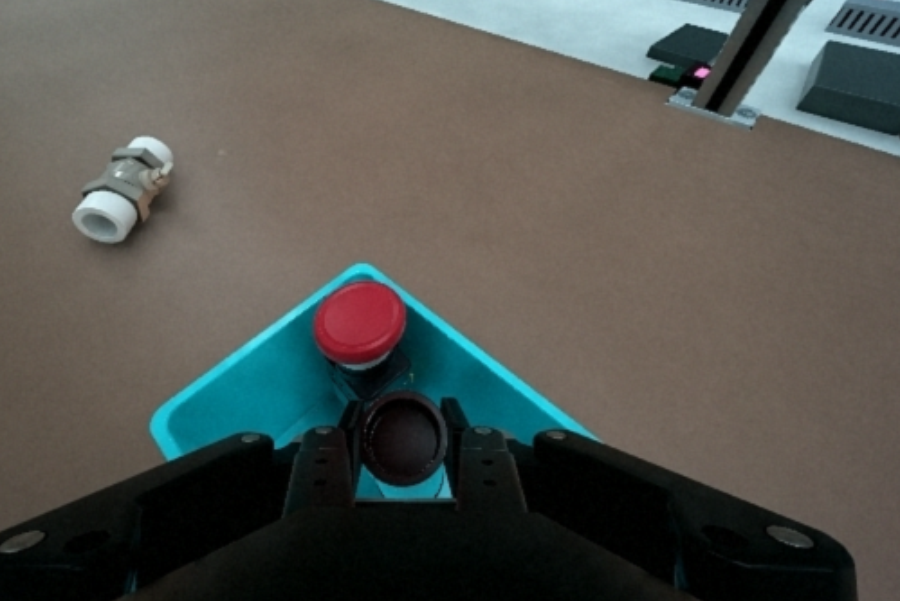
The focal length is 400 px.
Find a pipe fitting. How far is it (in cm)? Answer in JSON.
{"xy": [116, 190], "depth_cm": 29.4}
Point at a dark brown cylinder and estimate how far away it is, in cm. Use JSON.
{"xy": [413, 423], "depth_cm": 14.6}
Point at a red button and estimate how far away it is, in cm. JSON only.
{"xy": [372, 323], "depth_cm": 15.6}
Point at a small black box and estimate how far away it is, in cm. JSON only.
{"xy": [697, 73], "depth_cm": 46.9}
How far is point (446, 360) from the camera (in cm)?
17.9
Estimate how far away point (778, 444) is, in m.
0.210
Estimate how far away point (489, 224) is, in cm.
32.2
